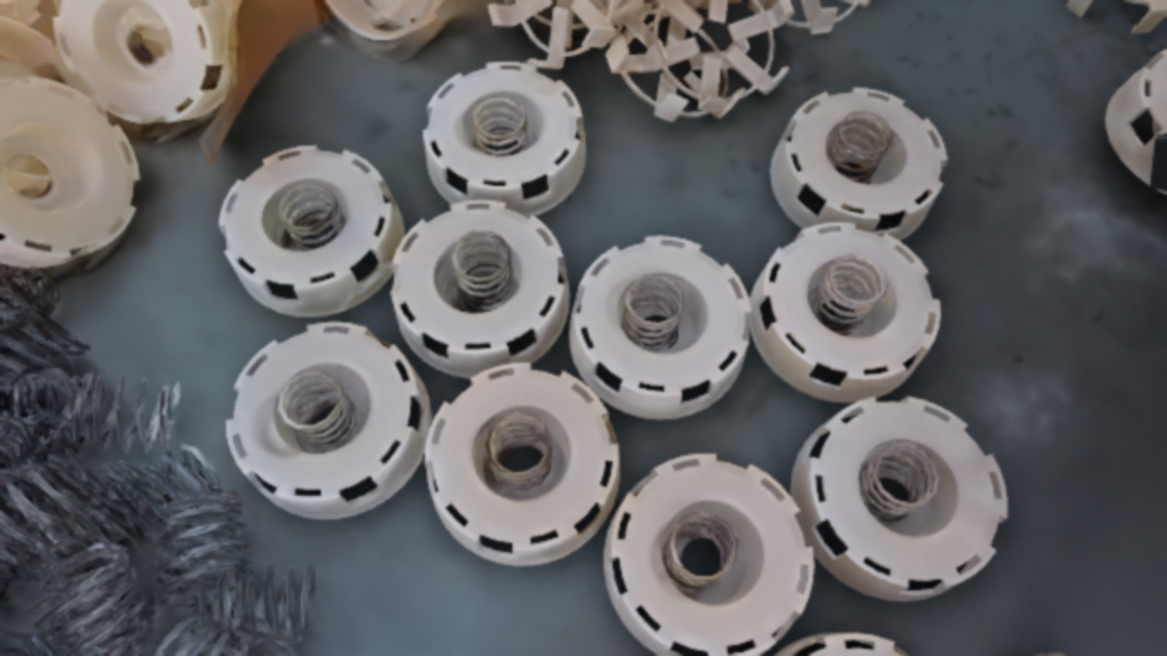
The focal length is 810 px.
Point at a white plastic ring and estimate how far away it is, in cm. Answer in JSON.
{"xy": [276, 250], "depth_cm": 29.8}
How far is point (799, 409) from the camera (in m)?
0.296
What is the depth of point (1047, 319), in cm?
31.2
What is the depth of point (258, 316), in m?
0.308
